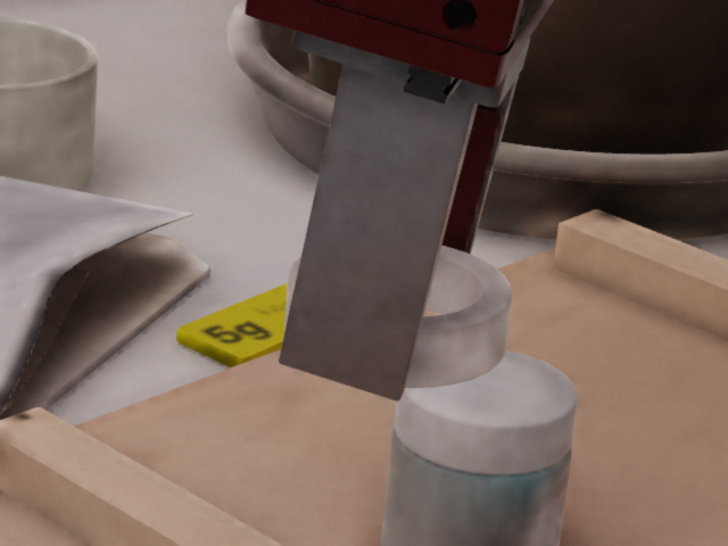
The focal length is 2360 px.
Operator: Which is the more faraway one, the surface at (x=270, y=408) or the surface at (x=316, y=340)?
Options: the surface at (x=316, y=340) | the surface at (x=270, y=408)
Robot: the surface at (x=270, y=408)
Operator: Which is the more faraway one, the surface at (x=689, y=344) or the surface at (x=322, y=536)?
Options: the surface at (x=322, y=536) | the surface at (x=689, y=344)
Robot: the surface at (x=689, y=344)
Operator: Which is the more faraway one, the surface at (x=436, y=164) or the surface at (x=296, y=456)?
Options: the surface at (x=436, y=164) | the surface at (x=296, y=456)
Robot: the surface at (x=296, y=456)
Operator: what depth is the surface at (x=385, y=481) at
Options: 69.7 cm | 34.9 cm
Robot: 69.7 cm
